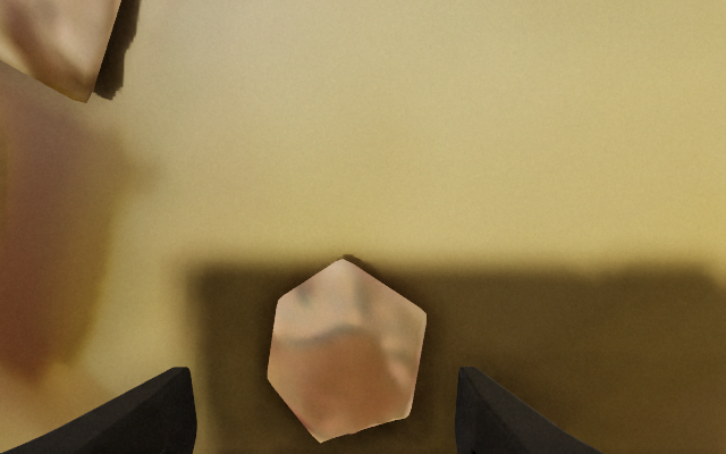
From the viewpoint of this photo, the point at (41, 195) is 10.2 cm away.
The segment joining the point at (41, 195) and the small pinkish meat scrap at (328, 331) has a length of 5.5 cm.
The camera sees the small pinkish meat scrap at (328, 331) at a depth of 10.5 cm.
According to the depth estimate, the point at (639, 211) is 10.2 cm from the camera.
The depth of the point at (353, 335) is 10.5 cm.
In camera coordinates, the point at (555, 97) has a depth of 9.5 cm.
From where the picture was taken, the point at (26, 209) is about 10.3 cm away.
